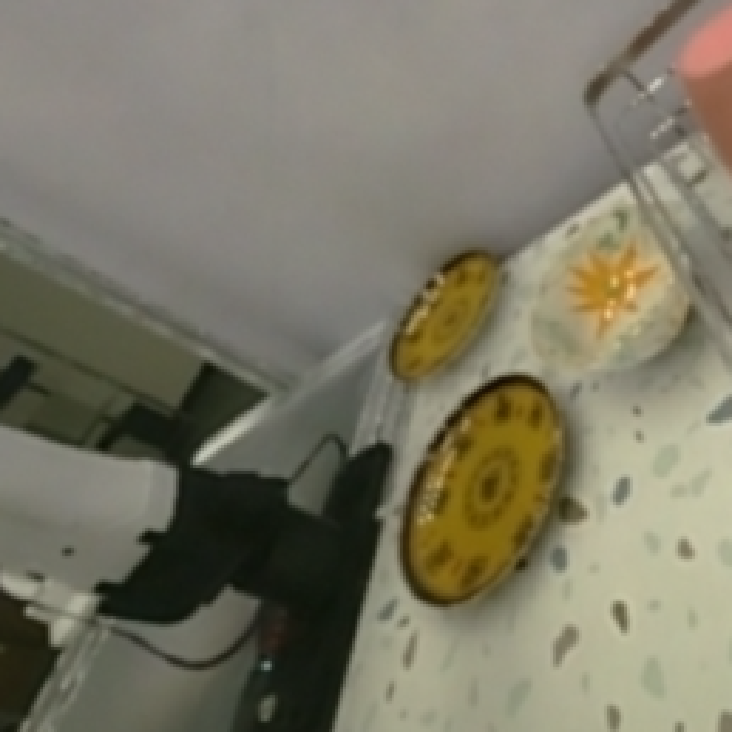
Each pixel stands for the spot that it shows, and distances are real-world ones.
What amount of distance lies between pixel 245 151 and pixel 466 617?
45.1cm

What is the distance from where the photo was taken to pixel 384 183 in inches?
23.30

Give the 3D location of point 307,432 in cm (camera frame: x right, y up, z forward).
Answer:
(-4.2, -5.3, 76.2)

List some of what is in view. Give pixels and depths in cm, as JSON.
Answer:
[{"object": "amber patterned plate", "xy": [480, 495], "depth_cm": 43.3}]

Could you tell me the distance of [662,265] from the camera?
355 mm

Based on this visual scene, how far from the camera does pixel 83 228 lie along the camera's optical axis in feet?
2.517

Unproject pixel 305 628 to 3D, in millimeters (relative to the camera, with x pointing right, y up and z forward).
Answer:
(-23, -173, 531)

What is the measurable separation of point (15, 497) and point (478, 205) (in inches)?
15.53

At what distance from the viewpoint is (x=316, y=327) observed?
81.0 centimetres

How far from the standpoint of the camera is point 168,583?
46.6 cm

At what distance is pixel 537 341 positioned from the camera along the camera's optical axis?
1.226ft

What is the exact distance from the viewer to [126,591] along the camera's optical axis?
462mm

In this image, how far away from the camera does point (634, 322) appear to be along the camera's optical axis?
1.197 ft

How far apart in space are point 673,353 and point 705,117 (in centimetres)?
15.5

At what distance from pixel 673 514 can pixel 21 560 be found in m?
0.356
